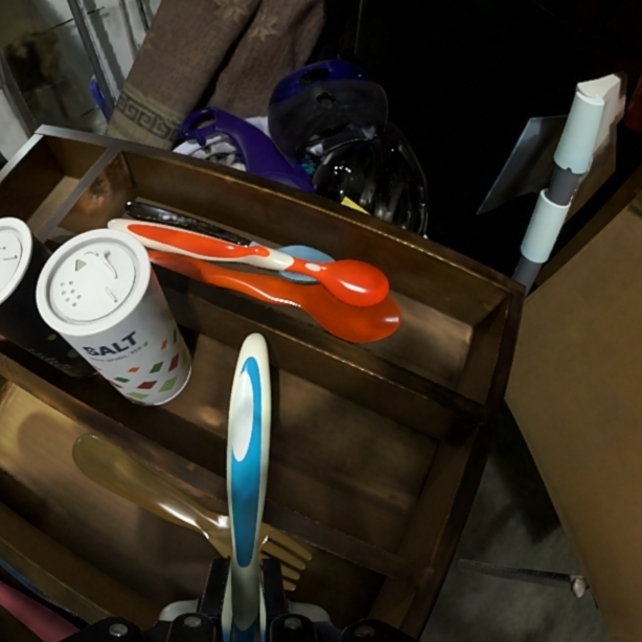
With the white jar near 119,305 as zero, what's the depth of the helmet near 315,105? 468mm
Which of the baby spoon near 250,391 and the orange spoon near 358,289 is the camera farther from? The orange spoon
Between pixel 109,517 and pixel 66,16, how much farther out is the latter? 610mm
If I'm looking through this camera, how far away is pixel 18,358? 193mm
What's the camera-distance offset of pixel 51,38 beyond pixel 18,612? 673mm
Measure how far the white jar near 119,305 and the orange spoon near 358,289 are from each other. 120mm
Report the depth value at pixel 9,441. 180mm
